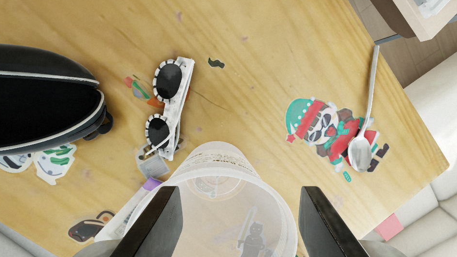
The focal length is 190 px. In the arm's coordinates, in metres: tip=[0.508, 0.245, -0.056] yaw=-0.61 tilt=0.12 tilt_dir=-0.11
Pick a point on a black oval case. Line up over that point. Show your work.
Black oval case: at (31, 91)
Where the gripper would land: (234, 173)
Offset right in the picture ~ -0.213 m
Offset up in the picture ~ 0.049 m
Picture right, in the arm's axes = (cos(yaw), sin(yaw)) = (cos(-0.61), sin(-0.61)) = (0.820, -0.573)
Picture up, in the arm's axes = (-sin(yaw), cos(yaw)) = (0.573, 0.820)
Move = offset right * picture right + offset up * picture up = -0.213 * (0.820, -0.573) + 0.049 * (0.573, 0.820) = (-0.147, 0.162) m
Target = tip + move = (0.508, 0.245) + (-0.147, 0.162) = (0.361, 0.407) m
Distance to move = sqrt((-0.147)**2 + 0.162**2) = 0.219 m
Already lined up (within 0.02 m)? 0.219 >= 0.02, so no
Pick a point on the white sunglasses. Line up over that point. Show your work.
White sunglasses: at (168, 77)
Where the gripper would land: (234, 173)
Offset right in the picture ~ -0.064 m
Offset up in the picture ~ 0.064 m
Picture right, in the arm's axes = (cos(yaw), sin(yaw)) = (cos(-0.61), sin(-0.61)) = (0.820, -0.573)
Picture up, in the arm's axes = (-sin(yaw), cos(yaw)) = (0.573, 0.820)
Move = offset right * picture right + offset up * picture up = -0.064 * (0.820, -0.573) + 0.064 * (0.573, 0.820) = (-0.016, 0.089) m
Target = tip + move = (0.508, 0.245) + (-0.016, 0.089) = (0.492, 0.334) m
Distance to move = sqrt((-0.016)**2 + 0.089**2) = 0.090 m
Already lined up (within 0.02 m)? 0.090 >= 0.02, so no
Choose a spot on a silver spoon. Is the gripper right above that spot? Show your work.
Silver spoon: at (361, 156)
Where the gripper would land: (234, 173)
Offset right in the picture ~ 0.189 m
Offset up in the picture ~ -0.040 m (measured in the arm's xy plane; from this camera angle, the point appears above the landing spot)
Picture right, in the arm's axes = (cos(yaw), sin(yaw)) = (cos(-0.61), sin(-0.61)) = (0.820, -0.573)
Picture up, in the arm's axes = (-sin(yaw), cos(yaw)) = (0.573, 0.820)
Move = offset right * picture right + offset up * picture up = 0.189 * (0.820, -0.573) + (-0.040) * (0.573, 0.820) = (0.132, -0.141) m
Target = tip + move = (0.508, 0.245) + (0.132, -0.141) = (0.640, 0.104) m
Distance to move = sqrt(0.132**2 + (-0.141)**2) = 0.193 m
Lined up (within 0.02 m)? 0.193 >= 0.02, so no
